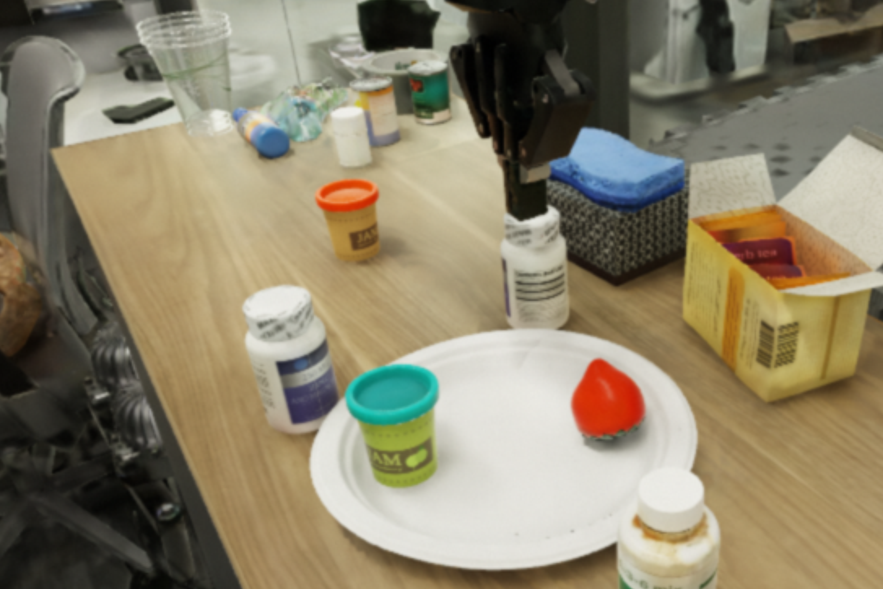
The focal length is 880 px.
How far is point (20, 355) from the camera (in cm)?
165.6
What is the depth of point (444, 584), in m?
0.441
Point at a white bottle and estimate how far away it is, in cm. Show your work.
Position in the image: (304, 392)
Opposite edges: (258, 387), (333, 369)
Size in the image = sqrt((333 - 258)**2 + (387 - 369)**2) = 77 px
Real size ~ 4.5 cm
Depth = focal length * real size / size in the image = 880 * 4.5 / 77 = 51.4 cm
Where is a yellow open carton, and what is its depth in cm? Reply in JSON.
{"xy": [823, 321], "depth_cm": 53.5}
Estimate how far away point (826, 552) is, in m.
0.450
